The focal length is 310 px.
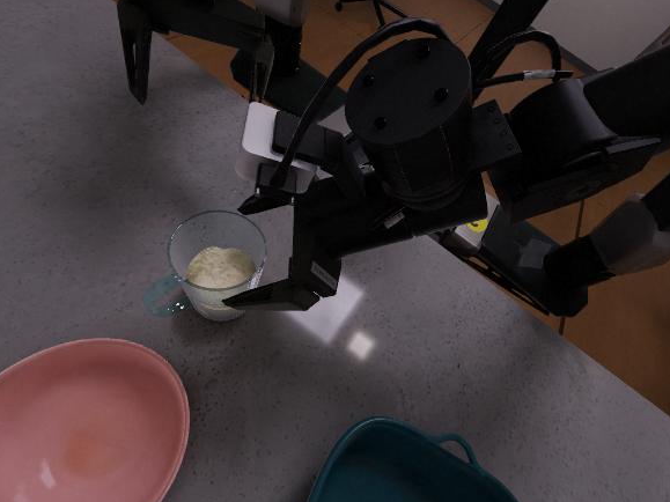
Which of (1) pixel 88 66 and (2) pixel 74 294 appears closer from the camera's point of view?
(2) pixel 74 294

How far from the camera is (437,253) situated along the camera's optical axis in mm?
490

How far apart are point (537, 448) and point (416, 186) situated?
42.6 cm

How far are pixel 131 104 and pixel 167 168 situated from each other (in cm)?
13.0

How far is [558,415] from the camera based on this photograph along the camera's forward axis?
1.328 ft

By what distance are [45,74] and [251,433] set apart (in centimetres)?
55.9

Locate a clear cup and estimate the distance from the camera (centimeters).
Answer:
(232,236), 33.1 centimeters

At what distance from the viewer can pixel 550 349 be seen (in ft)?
1.496

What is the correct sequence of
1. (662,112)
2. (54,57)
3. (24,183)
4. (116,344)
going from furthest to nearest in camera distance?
(54,57), (24,183), (116,344), (662,112)

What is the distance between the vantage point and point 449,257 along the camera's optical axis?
1.618 ft

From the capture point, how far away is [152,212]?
15.60 inches

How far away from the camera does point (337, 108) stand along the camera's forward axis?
598 mm

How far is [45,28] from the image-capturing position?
1.640 feet

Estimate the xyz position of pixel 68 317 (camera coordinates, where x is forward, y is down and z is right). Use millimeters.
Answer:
(318, 67, -263)

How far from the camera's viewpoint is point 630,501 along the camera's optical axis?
372 mm

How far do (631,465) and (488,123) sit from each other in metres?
0.534

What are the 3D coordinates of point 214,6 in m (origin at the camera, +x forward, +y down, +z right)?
(0.269, -0.208, -0.100)

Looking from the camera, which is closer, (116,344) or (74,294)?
(116,344)
